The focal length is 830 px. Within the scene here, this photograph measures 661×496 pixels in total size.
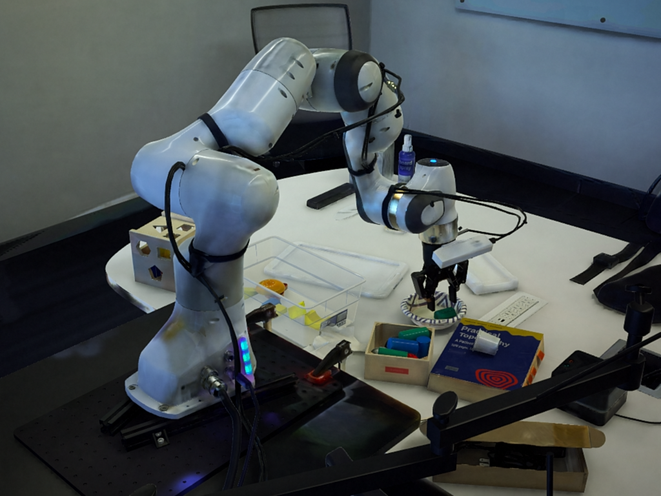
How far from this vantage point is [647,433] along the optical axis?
5.141 feet

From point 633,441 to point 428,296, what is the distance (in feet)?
1.752

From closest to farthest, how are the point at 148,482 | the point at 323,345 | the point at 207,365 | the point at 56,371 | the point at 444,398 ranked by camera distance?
the point at 444,398 → the point at 148,482 → the point at 207,365 → the point at 56,371 → the point at 323,345

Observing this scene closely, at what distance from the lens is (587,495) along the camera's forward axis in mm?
1417

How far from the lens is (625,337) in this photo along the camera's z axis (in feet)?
6.136

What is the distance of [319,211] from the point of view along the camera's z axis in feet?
8.199

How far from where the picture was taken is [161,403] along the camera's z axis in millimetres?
1303

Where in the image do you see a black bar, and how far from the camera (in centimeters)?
(318, 205), 250.3 centimeters

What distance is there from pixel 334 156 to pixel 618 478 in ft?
7.968

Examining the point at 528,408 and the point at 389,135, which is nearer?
the point at 528,408

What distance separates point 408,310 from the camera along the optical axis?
194.0 cm

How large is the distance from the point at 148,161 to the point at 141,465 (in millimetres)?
459

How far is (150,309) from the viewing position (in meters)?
1.990

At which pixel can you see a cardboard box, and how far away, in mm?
(565, 480), 1410 mm

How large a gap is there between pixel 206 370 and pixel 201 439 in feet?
0.354

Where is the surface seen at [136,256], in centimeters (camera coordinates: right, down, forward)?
(-48.3, 2.2, 205.6)

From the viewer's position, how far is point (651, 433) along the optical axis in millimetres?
1567

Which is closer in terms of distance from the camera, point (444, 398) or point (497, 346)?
point (444, 398)

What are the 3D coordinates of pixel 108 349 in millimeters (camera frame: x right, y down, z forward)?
(-414, 188, 1538)
